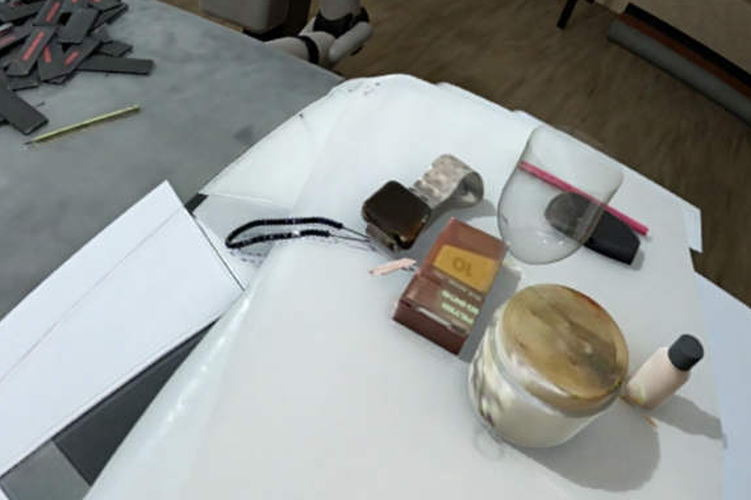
What does the cigarette pack near x=468, y=269 measure across? Measure in inches.
1.6 inches
Width of the clear tumbler near x=583, y=182 please. Measure in inches.
2.2 inches
Determine the physical width of the jar near x=575, y=345. Measure in inches.
3.2 inches
How long does the clear tumbler near x=583, y=182 measure from end to end? Measure in inches.
3.4 inches
